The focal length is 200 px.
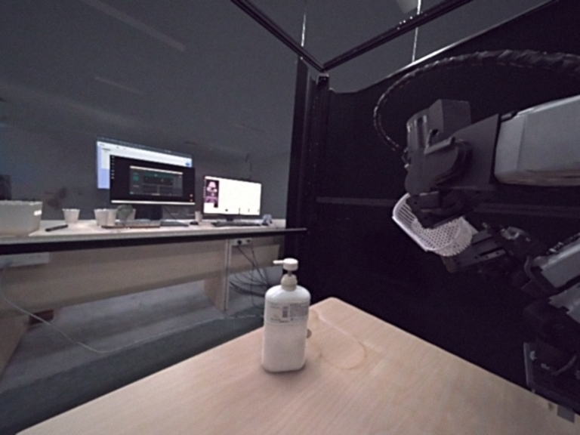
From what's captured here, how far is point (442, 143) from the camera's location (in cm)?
19.8

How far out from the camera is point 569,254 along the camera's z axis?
1.485 feet

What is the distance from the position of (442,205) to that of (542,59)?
0.142 metres

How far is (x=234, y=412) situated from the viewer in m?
0.352

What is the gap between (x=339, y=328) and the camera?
2.009 ft

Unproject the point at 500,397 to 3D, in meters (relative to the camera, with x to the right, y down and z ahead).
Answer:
(0.437, 0.375, 0.418)

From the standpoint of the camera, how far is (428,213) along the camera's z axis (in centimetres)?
34.2

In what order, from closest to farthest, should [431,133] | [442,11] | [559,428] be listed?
[431,133] < [559,428] < [442,11]

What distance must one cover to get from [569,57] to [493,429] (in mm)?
555

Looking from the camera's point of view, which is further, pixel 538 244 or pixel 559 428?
pixel 538 244

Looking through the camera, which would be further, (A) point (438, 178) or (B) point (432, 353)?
(B) point (432, 353)

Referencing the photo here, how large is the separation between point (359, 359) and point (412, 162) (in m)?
0.478

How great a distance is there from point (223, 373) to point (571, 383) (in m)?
0.757

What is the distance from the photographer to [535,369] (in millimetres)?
471

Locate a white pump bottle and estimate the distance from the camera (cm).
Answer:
(285, 322), 43.1 cm

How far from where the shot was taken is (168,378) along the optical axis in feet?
1.335

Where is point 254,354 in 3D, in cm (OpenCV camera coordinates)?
(-8.7, 33.2, 48.7)

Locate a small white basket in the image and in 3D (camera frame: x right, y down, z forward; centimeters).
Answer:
[461, 226], at (30.8, 1.7, 36.1)

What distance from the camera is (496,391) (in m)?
0.432
